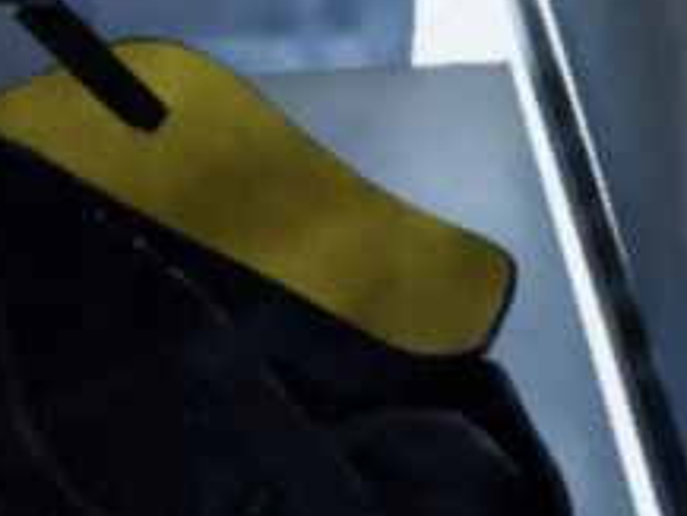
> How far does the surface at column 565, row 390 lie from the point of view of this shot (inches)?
23.0 inches or so.
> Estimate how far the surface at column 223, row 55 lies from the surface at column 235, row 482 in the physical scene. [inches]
~10.1 inches
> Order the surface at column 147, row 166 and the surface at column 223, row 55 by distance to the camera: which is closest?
the surface at column 147, row 166
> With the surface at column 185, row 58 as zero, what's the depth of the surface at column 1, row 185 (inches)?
Just about -5.3 inches.
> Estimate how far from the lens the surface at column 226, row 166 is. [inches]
The depth is 22.8 inches.
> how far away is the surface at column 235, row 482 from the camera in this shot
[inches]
The surface at column 235, row 482 sits about 19.2 inches away.
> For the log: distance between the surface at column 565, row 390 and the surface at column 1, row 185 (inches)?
My estimate is 8.2 inches.
